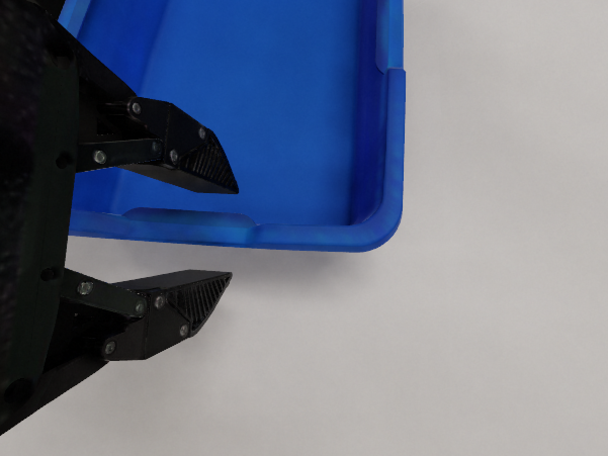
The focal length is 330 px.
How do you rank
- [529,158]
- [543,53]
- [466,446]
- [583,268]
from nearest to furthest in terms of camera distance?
[466,446] < [583,268] < [529,158] < [543,53]

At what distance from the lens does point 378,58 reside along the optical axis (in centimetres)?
21.3

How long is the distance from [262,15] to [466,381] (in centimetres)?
35.9

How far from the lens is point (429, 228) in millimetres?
249

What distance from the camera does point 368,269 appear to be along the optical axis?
9.62 inches

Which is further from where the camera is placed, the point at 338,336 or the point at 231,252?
the point at 231,252

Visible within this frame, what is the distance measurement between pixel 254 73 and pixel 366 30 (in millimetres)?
105

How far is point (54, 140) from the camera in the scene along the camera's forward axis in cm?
7.2

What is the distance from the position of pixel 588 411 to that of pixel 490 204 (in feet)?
0.50

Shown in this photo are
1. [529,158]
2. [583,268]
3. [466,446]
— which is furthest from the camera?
[529,158]

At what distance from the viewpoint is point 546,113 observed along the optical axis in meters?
0.27

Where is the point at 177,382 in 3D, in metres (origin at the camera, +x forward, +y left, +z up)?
(0.236, 0.084, -0.104)

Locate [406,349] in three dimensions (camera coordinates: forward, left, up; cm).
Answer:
(22.7, -7.2, -8.5)

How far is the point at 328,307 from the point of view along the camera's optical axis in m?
0.24

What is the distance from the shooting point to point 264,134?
27.9 cm

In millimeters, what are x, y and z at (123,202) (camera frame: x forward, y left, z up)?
(273, 140, 20)

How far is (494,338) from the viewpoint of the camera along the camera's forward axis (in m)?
0.22

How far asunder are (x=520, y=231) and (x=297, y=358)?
194mm

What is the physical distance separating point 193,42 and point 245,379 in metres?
0.29

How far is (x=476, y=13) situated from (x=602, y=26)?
123mm

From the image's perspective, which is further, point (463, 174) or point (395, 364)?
point (463, 174)

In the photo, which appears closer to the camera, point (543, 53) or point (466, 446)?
point (466, 446)

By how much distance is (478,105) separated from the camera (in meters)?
0.27
